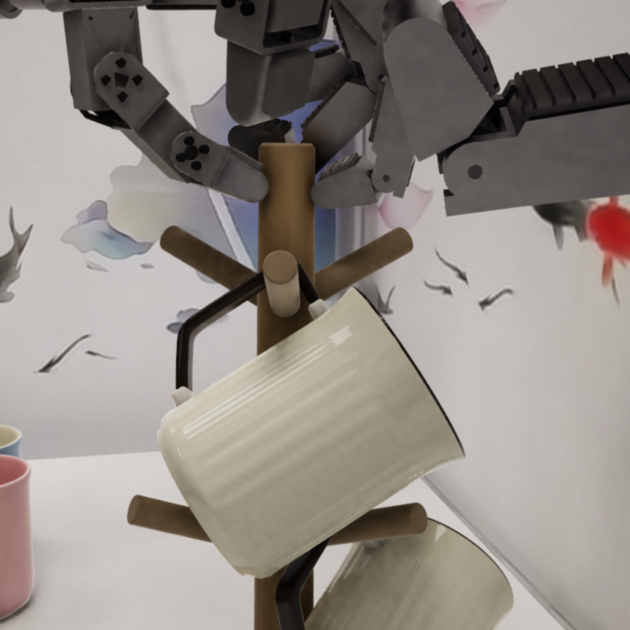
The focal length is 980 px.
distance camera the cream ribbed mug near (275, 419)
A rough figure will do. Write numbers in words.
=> Thirty-six centimetres.
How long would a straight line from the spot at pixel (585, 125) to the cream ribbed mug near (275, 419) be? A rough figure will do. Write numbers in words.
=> Twenty centimetres.
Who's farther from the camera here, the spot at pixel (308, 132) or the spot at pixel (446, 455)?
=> The spot at pixel (308, 132).
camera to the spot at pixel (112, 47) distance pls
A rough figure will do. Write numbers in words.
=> Thirty-seven centimetres.
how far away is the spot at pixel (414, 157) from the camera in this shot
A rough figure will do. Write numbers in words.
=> Forty-one centimetres.
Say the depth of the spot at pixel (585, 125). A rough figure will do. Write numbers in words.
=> Nineteen centimetres.
